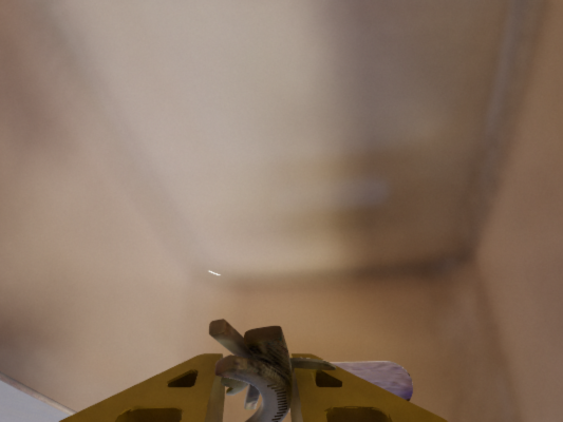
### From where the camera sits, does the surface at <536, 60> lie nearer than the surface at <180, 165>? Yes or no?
Yes.

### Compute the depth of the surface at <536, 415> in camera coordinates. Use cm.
23.2 cm.

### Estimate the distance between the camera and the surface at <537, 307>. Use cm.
21.7 cm.

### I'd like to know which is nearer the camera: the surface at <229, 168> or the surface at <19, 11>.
The surface at <19, 11>.

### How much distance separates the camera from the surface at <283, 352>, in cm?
9.4 cm.

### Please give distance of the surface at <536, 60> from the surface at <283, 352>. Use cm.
14.7 cm.

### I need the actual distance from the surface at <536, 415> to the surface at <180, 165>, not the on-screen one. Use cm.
19.7 cm.

